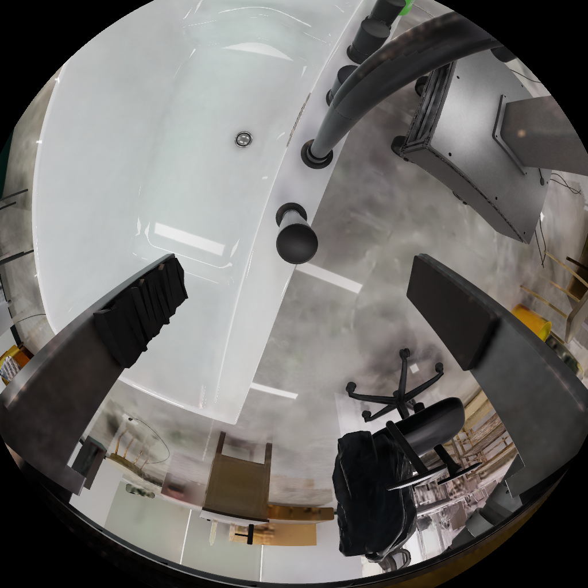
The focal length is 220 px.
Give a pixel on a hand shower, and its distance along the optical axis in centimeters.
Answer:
[290, 245], 14.7 centimeters

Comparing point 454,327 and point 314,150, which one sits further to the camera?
point 314,150

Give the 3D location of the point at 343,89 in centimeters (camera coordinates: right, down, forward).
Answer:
(2.7, -11.2, 8.5)

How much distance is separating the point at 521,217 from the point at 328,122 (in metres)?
0.74

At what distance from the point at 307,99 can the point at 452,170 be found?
41.1 cm

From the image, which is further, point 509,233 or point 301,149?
point 509,233

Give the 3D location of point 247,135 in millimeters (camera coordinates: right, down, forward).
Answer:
(-155, -532, 611)

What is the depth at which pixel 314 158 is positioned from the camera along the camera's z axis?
0.25m

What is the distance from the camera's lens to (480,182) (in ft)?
1.26

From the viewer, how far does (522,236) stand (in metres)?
0.43

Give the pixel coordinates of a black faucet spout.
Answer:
(352, 99)

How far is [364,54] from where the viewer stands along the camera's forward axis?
0.571 feet

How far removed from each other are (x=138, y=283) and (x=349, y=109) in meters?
0.14

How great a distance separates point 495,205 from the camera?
41.3 centimetres

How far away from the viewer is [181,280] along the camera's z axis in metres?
0.09

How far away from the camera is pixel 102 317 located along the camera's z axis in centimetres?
4.1

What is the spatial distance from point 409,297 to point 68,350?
11.5 centimetres

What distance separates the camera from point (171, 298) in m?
0.08

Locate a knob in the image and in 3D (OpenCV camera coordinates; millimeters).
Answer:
[357,49], at (89, -342, 168)

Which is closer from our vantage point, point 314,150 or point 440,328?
point 440,328
